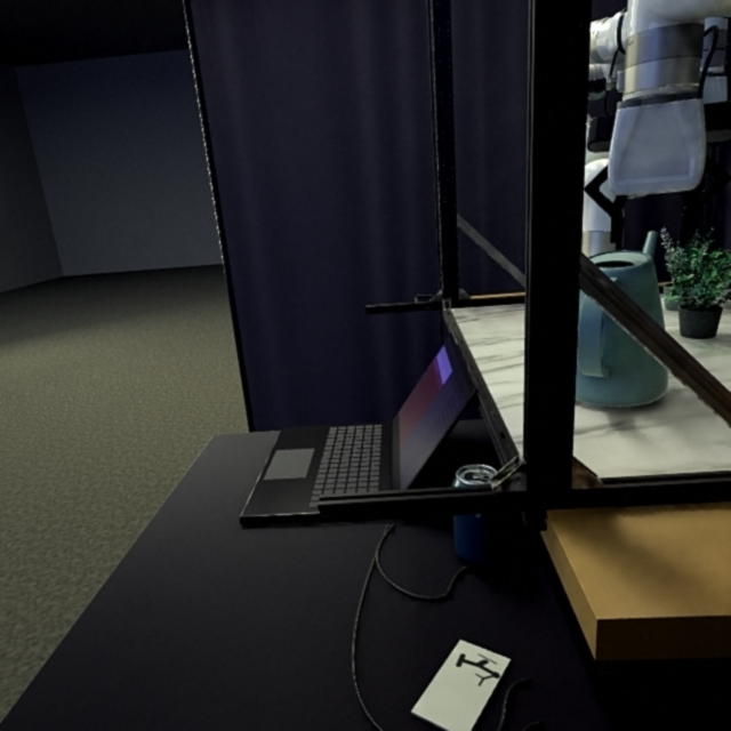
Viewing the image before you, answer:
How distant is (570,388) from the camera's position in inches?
18.96

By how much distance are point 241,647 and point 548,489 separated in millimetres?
402

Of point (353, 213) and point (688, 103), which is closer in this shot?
point (688, 103)

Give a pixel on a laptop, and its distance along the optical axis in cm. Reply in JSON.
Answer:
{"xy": [296, 464], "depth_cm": 105.5}

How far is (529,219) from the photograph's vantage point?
0.455 m

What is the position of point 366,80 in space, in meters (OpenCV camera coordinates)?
(0.002, -0.926, 1.833)

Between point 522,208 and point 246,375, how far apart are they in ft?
3.914

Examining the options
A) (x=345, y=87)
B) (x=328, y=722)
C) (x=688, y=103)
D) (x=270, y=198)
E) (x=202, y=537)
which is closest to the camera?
(x=328, y=722)

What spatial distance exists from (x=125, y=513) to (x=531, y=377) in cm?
196.9

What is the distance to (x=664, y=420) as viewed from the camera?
0.676 meters

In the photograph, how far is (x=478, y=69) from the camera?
1761 mm

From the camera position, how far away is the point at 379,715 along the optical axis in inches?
21.76

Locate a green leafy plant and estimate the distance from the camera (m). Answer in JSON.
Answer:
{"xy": [708, 320], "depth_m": 0.961}

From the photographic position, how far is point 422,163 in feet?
6.164

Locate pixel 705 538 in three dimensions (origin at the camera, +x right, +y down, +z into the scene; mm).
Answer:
(277, 141, 460)

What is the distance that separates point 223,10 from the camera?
184.5 centimetres

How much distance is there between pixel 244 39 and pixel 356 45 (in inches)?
14.78

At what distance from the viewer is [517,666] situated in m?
0.595

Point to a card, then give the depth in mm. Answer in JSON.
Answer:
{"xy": [479, 666], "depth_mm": 595}

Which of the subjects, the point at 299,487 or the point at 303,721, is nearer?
the point at 303,721
